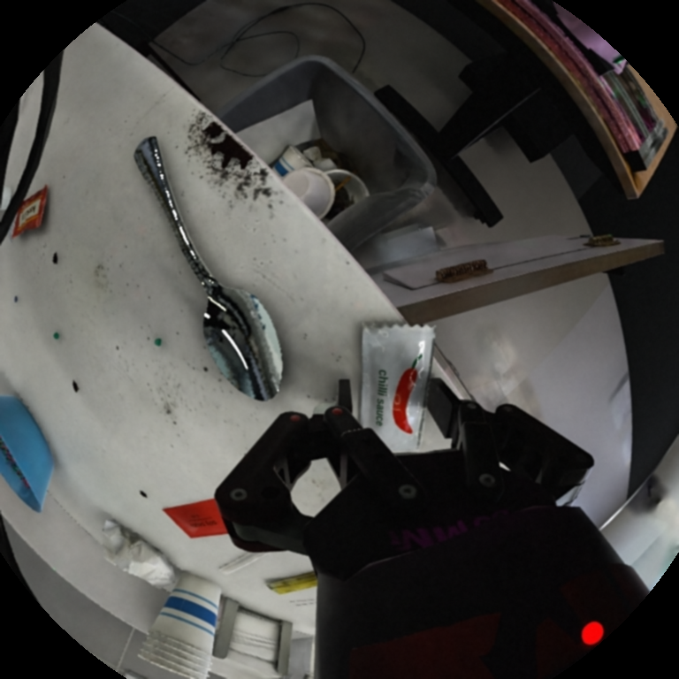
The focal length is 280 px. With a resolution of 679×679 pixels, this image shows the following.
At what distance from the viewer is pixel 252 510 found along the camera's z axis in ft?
0.214

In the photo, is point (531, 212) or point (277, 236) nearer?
point (277, 236)

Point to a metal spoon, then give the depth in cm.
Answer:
[251,340], 15.2 cm

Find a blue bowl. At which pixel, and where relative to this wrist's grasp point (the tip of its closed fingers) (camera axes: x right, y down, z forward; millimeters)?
(47, 450), offset (-396, 106, 13)

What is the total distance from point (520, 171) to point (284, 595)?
1.503 metres

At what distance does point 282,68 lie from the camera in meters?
0.340

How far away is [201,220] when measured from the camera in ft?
0.453

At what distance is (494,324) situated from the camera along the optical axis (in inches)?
41.06

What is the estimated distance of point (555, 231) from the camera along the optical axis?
92.7cm

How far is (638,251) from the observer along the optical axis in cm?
17.7

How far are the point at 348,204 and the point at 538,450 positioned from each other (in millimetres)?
694

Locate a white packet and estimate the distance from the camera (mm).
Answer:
(401,386), 158 mm

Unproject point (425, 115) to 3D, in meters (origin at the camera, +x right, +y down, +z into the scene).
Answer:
(0.345, -0.897, 0.811)

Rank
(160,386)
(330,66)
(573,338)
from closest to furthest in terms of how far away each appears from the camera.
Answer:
(160,386)
(330,66)
(573,338)

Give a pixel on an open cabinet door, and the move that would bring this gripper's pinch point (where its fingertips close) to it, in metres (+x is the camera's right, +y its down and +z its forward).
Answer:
(518,267), offset (0.141, -0.101, 0.050)

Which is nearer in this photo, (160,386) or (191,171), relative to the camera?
(191,171)

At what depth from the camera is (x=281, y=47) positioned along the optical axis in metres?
0.699

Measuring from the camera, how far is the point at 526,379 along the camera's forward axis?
1.117 meters

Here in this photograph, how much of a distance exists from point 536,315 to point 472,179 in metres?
0.672

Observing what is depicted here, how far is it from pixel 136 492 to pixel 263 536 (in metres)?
0.250

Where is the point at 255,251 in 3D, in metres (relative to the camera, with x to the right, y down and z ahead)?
(-0.047, -0.049, 0.144)
